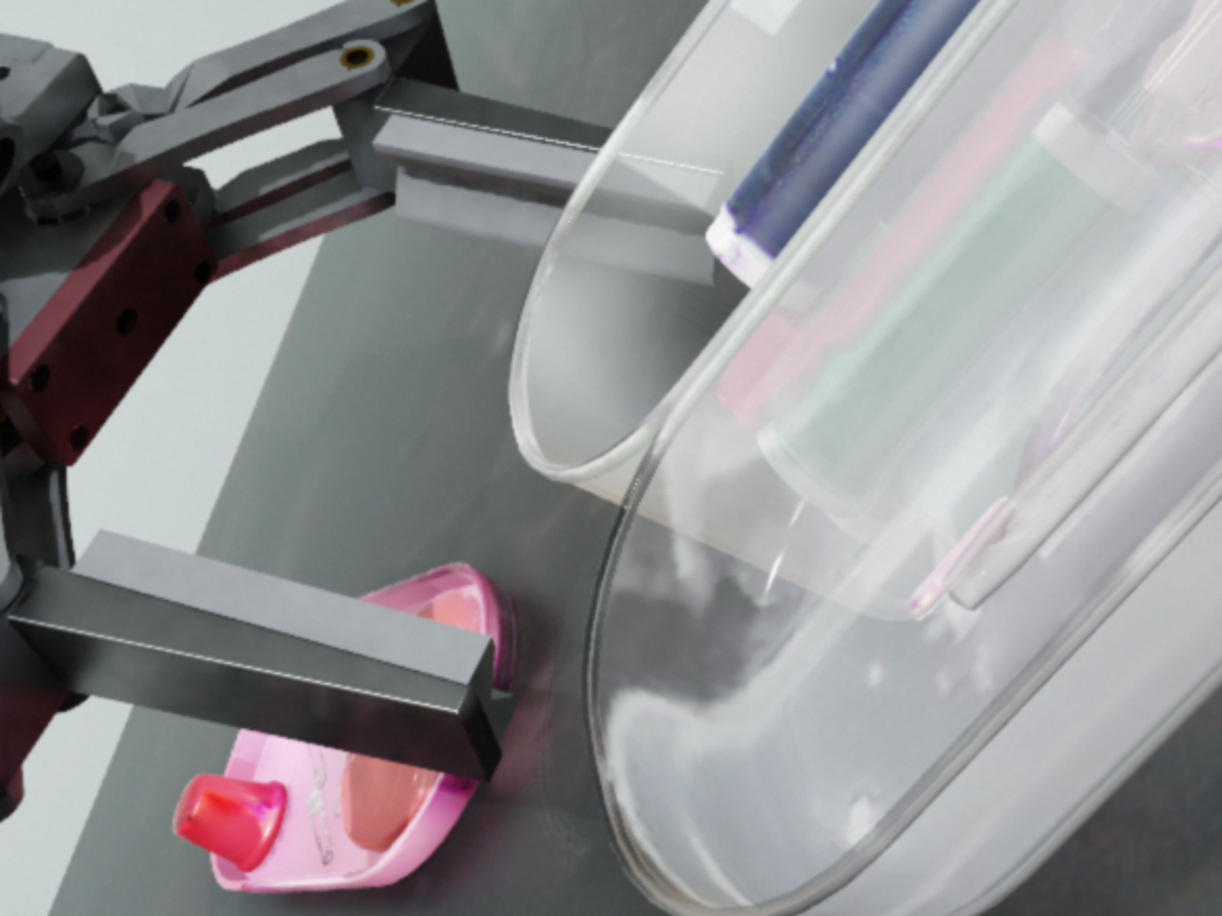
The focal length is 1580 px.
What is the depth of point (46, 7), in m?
1.425
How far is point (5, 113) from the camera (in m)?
0.266
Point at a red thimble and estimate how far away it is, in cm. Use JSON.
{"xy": [207, 823], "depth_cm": 34.9}
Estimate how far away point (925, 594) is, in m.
0.152
